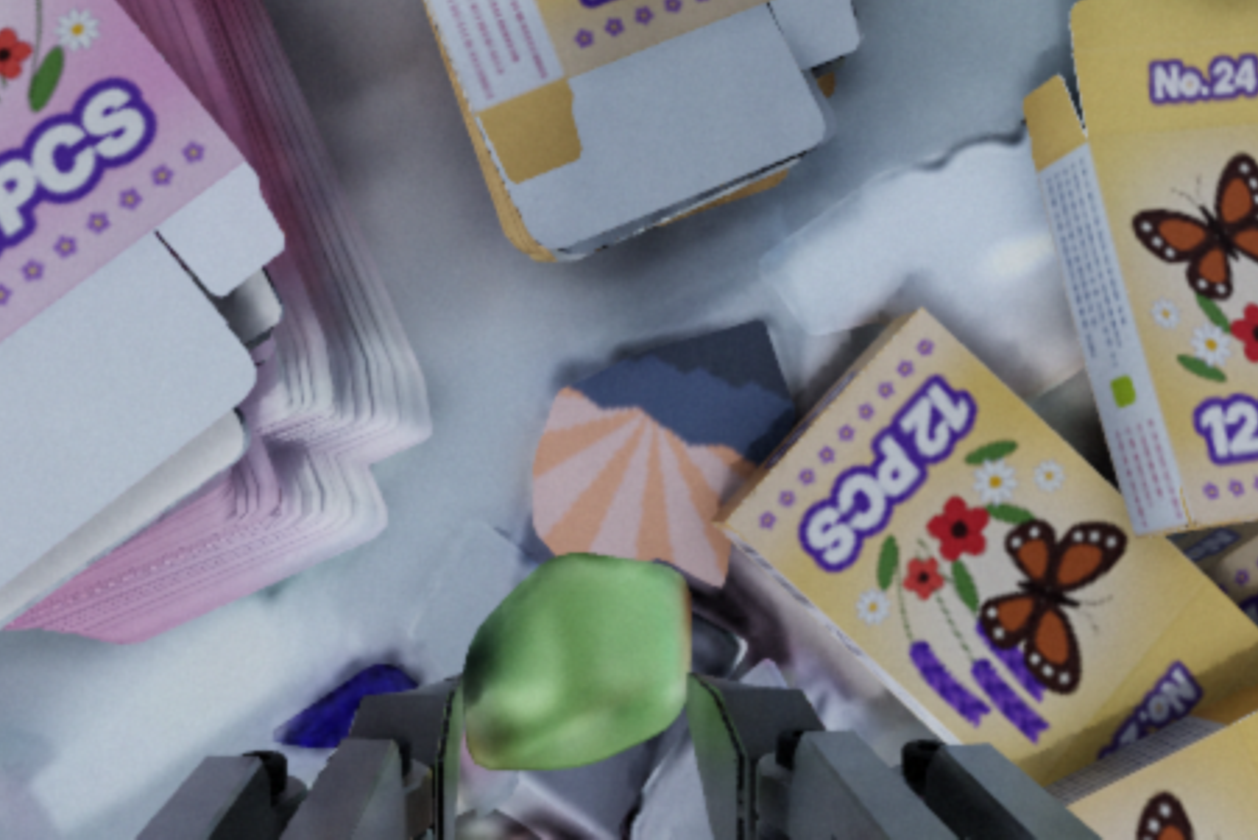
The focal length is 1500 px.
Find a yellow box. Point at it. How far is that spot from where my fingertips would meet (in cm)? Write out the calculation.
Where the fingertips would meet: at (574, 690), depth ≈ 22.6 cm
Yellow box: at (1041, 595), depth ≈ 33.1 cm
Forward = object depth − fingertip depth = 33.1 − 22.6 = 10.5 cm
Right of the fingertips ≈ 10.3 cm
Down from the fingertips ≈ 0.6 cm
Total distance = √(forward² + right² + down²) = √(10.5² + 10.3² + 0.6²) = 14.7 cm
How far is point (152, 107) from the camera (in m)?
0.256
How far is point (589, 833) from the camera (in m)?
0.347
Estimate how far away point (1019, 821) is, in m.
0.128
